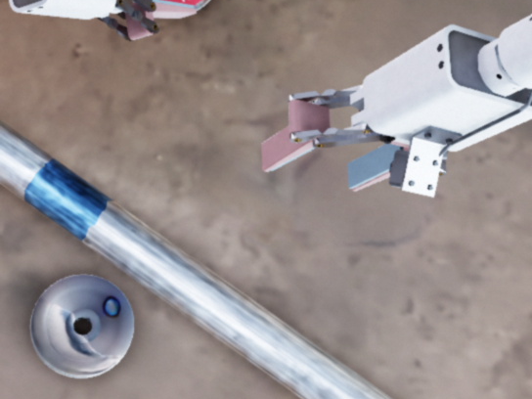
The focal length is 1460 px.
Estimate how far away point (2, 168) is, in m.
1.236
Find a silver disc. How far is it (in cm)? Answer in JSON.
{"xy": [68, 350], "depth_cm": 123.1}
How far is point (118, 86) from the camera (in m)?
1.305
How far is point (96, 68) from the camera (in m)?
1.306
